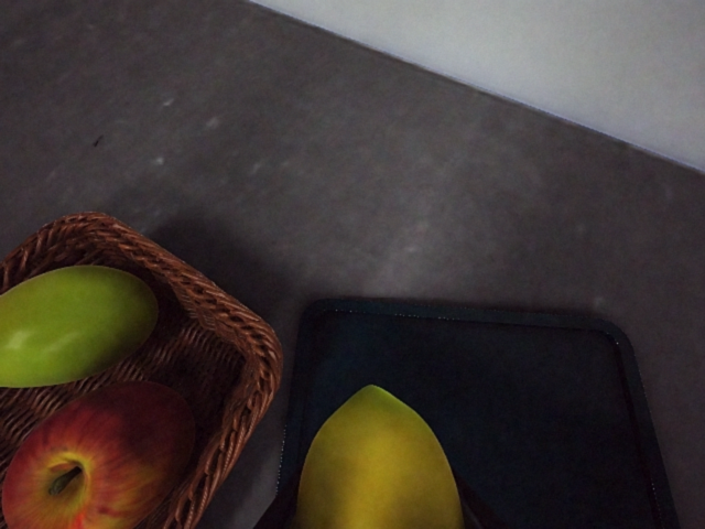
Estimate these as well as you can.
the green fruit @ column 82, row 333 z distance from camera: 6 inches
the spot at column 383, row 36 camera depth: 12 inches
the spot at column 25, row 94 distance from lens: 12 inches
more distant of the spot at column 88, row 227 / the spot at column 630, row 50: the spot at column 630, row 50
